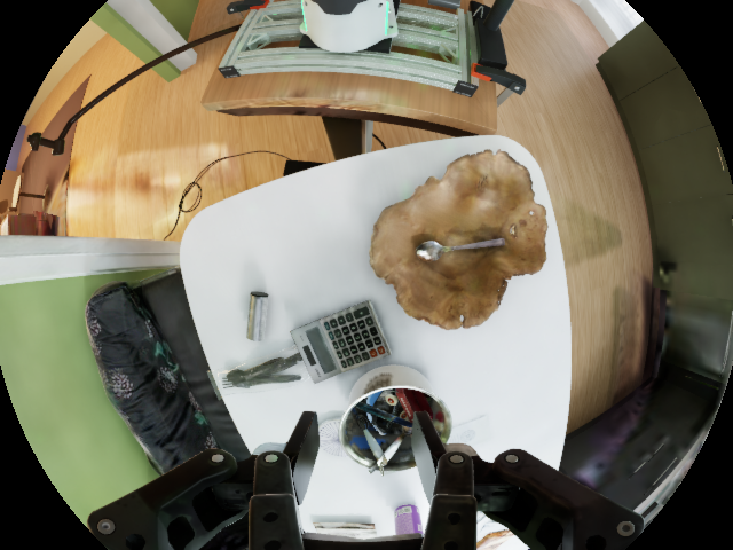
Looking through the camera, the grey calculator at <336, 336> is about 0.42 m away.
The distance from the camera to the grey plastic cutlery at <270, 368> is 0.42 m.
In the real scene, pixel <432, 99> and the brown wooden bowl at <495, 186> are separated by 0.20 m, point to point.
